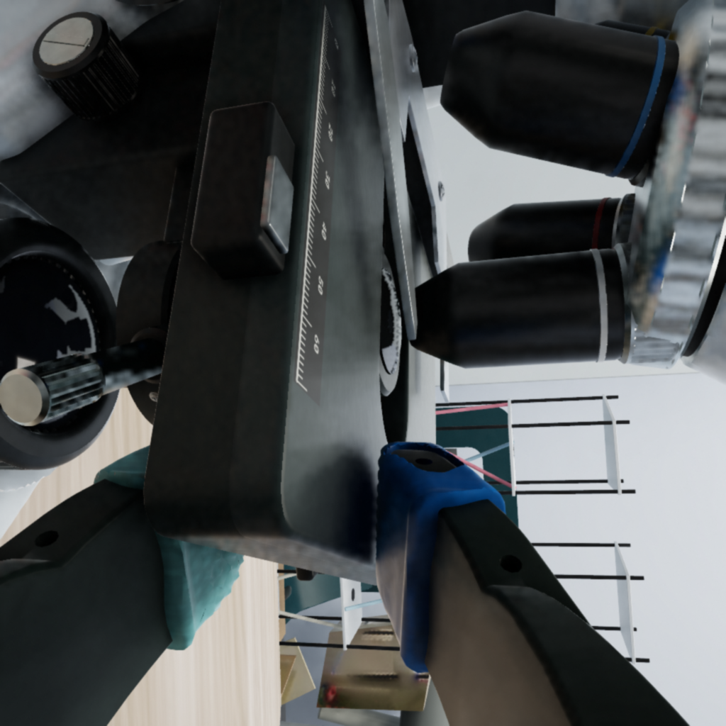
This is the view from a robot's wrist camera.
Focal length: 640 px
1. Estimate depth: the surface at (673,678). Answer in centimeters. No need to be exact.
About 158 cm.
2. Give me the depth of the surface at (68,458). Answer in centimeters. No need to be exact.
About 17 cm.
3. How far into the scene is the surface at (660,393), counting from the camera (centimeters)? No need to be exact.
About 164 cm.
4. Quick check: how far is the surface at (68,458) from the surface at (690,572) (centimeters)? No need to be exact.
About 175 cm.
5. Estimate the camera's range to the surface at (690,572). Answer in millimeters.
About 1590 mm.
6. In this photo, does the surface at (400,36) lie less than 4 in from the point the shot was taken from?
Nope.
